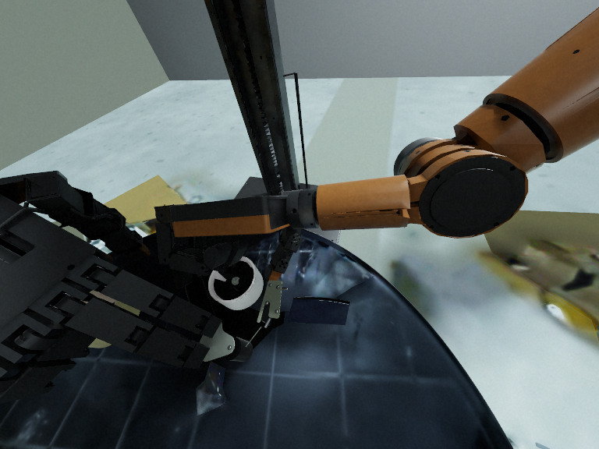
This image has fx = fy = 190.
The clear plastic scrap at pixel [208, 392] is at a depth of 0.276 m.
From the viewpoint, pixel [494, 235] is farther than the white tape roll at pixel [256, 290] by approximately 0.777 m.
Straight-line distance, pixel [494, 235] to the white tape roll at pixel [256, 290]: 1.441 m.
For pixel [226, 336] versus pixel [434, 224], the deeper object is pixel [226, 336].
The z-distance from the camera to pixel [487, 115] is 0.170 m.
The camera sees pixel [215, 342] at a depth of 0.265 m.
